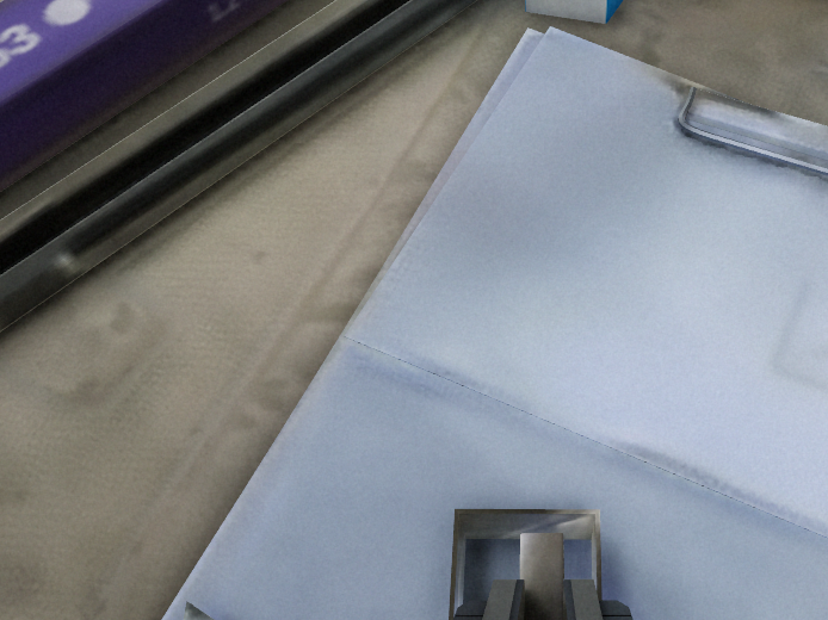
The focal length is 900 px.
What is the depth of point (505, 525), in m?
0.258
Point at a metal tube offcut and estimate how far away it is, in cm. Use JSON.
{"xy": [464, 529], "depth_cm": 26.3}
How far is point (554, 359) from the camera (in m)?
0.299
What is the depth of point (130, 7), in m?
0.353
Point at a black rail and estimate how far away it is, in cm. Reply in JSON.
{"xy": [326, 69], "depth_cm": 36.2}
